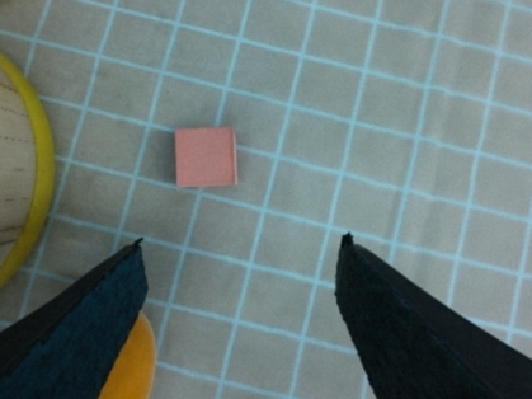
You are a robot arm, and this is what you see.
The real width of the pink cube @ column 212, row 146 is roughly 3.5 cm.
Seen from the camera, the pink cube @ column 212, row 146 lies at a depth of 13.9 cm.
